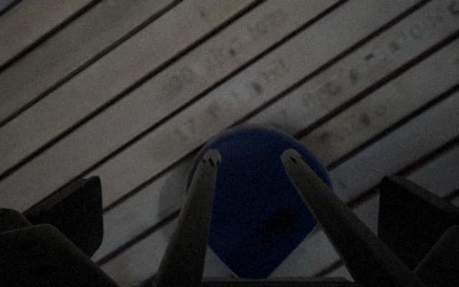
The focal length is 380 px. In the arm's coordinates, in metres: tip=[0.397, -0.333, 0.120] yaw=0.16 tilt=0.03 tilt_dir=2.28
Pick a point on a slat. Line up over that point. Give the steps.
Slat: pixel (444, 18)
Spot straight below the gripper: (238, 179)
Offset right in the image ~ 0.097 m
Offset up in the image ~ 0.070 m
Image right, in the arm's axes = (cos(yaw), sin(yaw)) = (cos(0.16), sin(0.16)) = (0.987, 0.159)
Image up, in the arm's axes = (-sin(yaw), cos(yaw)) = (-0.159, 0.987)
Move = offset right * image right + offset up * image up = 0.097 * (0.987, 0.159) + 0.070 * (-0.159, 0.987) = (0.085, 0.085) m
Goal = tip + move = (0.397, -0.333) + (0.085, 0.085) = (0.482, -0.248) m
Length of the move = sqrt(0.085**2 + 0.085**2) = 0.120 m
Lined up before the move (within 0.02 m)? 0.120 >= 0.02, so no
